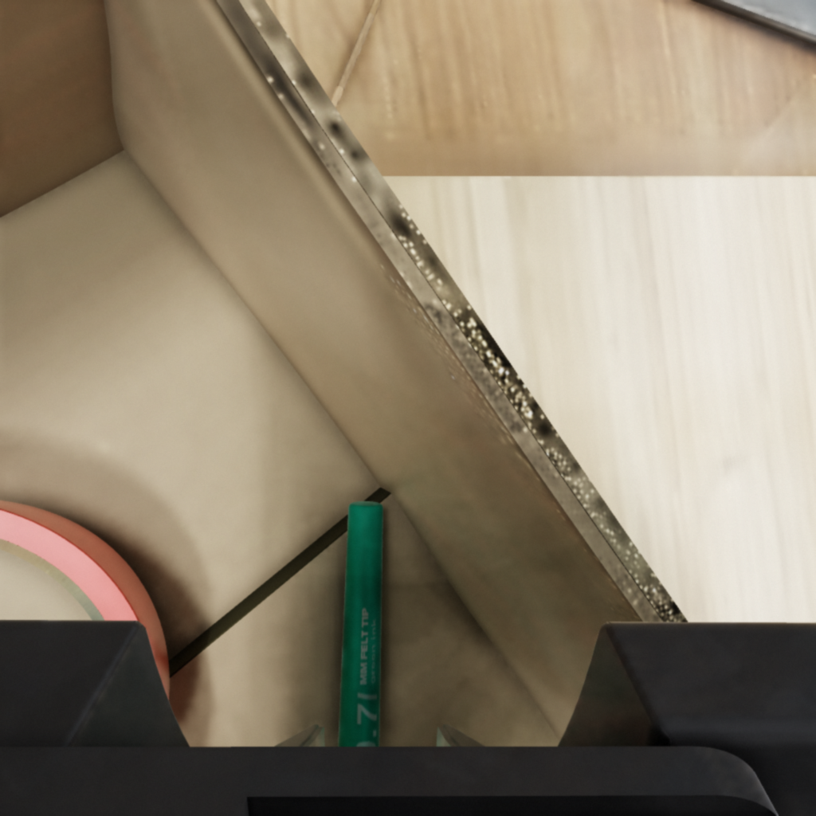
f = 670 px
is the spot at pixel (340, 735) left of the jaws Answer: yes
distance left right from fingers to the spot at pixel (788, 600)? A rough figure will do. Answer: 14 cm to the right
What distance is the spot at pixel (5, 184) from the camera at? A rough figure will do. Answer: 14 cm
